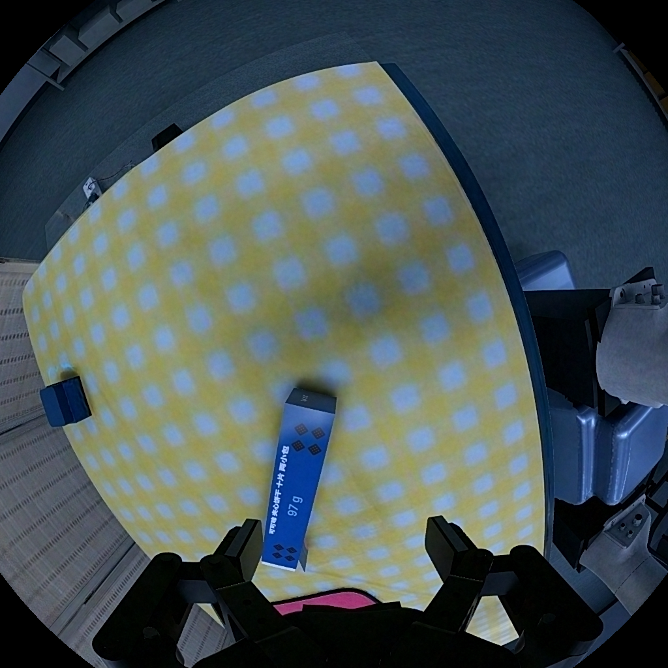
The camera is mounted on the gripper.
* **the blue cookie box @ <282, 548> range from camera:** 11 inches
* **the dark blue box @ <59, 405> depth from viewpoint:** 10 inches
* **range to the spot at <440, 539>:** 4 inches
